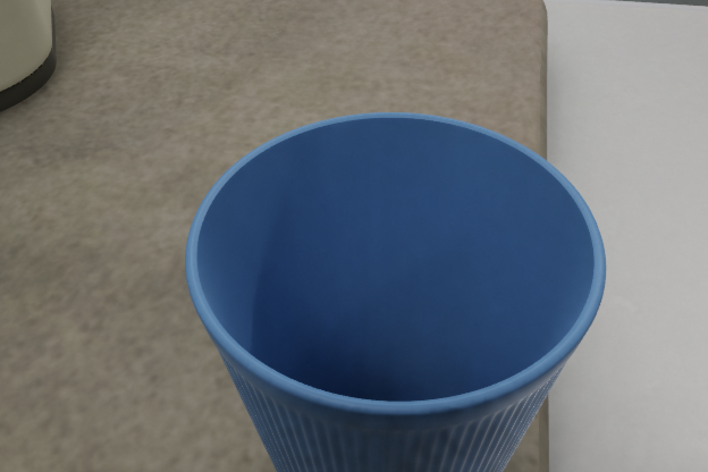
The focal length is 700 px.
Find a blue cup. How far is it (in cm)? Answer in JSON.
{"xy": [444, 268], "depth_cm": 18.9}
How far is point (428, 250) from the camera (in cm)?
18.7
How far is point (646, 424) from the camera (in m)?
0.29
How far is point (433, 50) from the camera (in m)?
0.40
